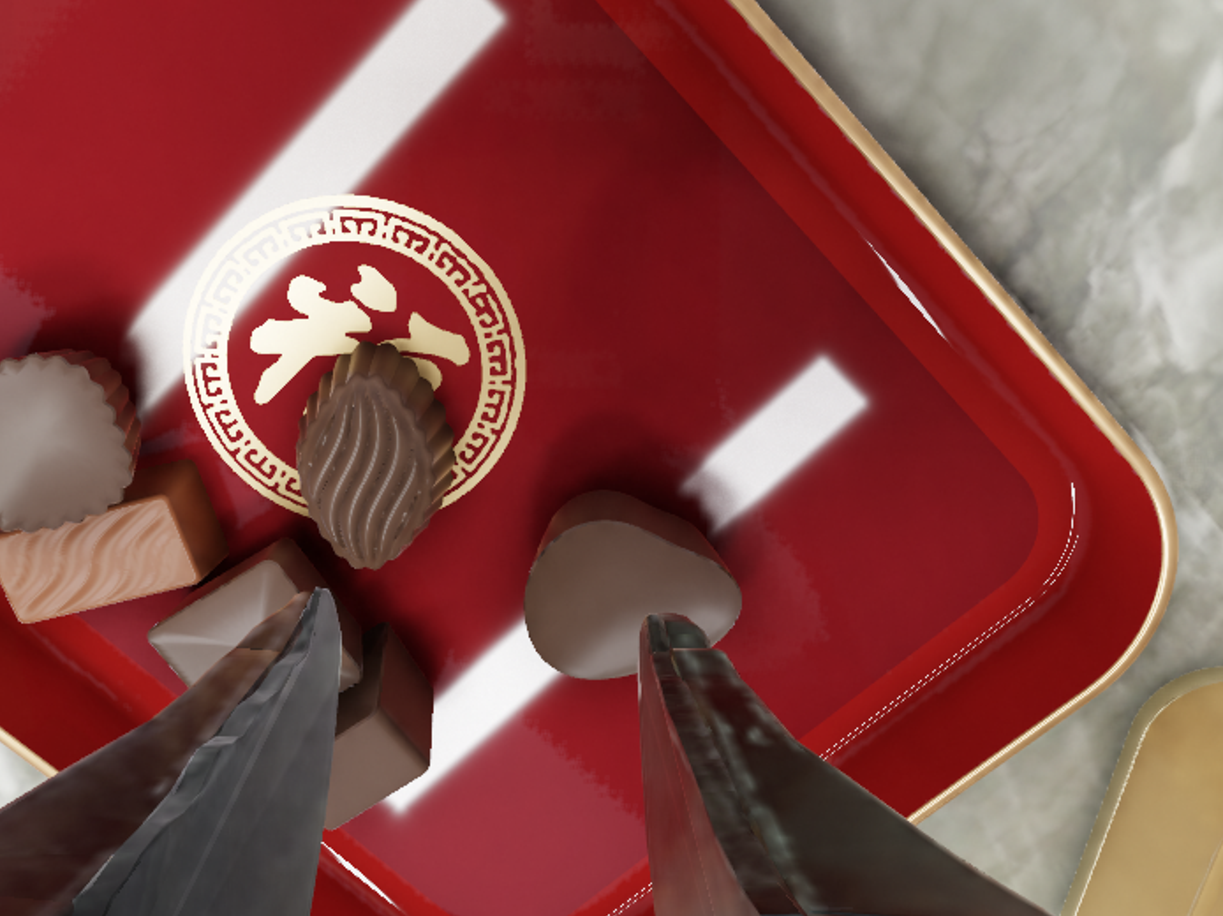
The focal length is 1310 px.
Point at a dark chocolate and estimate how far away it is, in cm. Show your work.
Location: (370, 501)
Edges: (319, 384), (428, 526)
Apparent size = √((428 - 319)² + (526 - 384)²) = 179 px
Physical size ≈ 3.0 cm
Depth = focal length × physical size / apparent size = 1310 × 3.0 / 179 = 22.0 cm
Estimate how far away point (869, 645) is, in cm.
23.1
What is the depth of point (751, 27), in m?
0.174
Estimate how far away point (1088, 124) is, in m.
0.199
